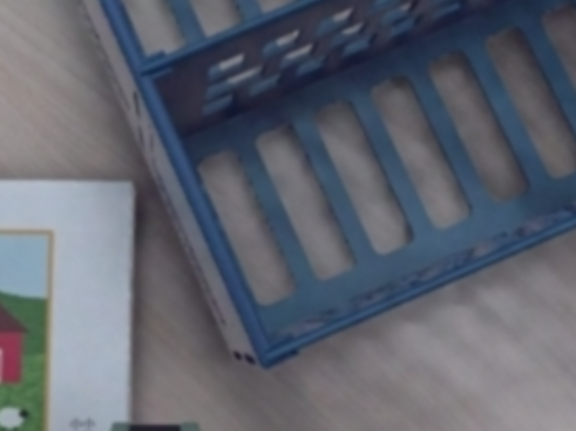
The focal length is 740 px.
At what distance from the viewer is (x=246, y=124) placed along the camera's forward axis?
285 millimetres

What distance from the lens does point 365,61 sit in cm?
29.6

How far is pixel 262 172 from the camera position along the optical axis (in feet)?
0.928

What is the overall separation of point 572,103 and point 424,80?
0.185 feet

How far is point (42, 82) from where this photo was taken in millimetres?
281

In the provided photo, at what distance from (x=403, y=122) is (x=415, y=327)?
7.9 cm

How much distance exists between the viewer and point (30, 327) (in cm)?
25.1

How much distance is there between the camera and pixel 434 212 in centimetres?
29.7

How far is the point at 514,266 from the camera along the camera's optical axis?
0.978ft

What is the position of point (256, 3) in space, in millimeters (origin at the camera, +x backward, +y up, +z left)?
(-294, 82, 13)

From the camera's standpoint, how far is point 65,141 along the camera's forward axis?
27.9 cm

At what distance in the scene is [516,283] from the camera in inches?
11.70

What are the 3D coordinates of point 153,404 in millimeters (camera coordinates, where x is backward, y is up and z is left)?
(-268, -70, 50)

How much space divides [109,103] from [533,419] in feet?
0.650

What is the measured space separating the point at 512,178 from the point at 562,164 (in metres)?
0.020

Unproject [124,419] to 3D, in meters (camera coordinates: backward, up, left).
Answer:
(-0.251, -0.072, 0.057)
